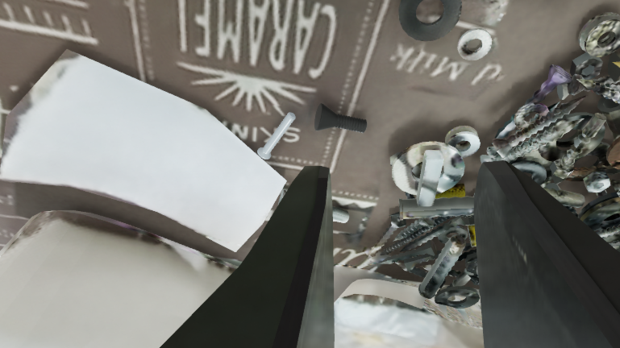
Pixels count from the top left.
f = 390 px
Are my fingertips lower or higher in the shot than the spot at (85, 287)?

In the shot, the fingertips appear higher than the spot at (85, 287).

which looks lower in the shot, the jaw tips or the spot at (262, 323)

In the shot, the spot at (262, 323) appears lower than the jaw tips.

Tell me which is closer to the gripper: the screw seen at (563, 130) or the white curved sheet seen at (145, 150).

Should be the screw.

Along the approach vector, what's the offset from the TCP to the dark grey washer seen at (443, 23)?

46 mm more.

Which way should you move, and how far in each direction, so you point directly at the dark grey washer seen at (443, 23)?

Move the gripper 13 mm right and 30 mm up.

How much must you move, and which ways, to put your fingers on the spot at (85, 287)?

Should be 108 mm left, 59 mm down and 41 mm forward.

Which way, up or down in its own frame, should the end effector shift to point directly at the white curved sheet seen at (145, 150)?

In the gripper frame, the vertical direction toward the white curved sheet seen at (145, 150) is down.

